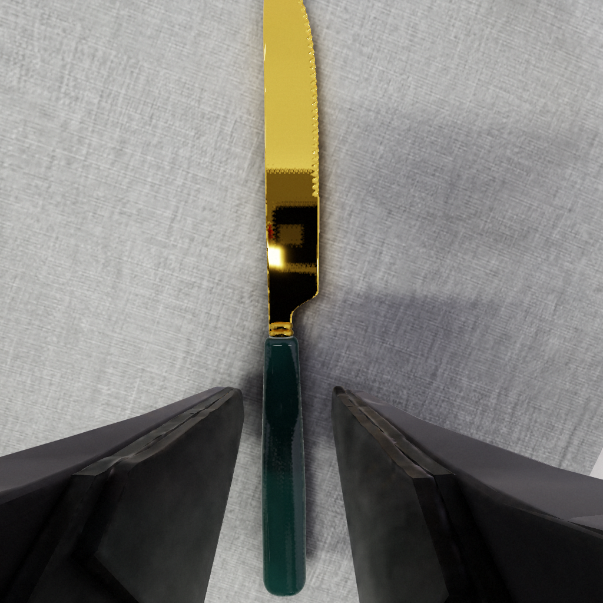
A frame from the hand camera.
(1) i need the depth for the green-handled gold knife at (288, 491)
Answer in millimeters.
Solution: roughly 101 mm
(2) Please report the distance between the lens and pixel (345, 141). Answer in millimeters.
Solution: roughly 103 mm
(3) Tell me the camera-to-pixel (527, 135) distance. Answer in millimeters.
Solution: roughly 104 mm
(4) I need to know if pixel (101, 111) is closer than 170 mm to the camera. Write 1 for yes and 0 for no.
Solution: 1
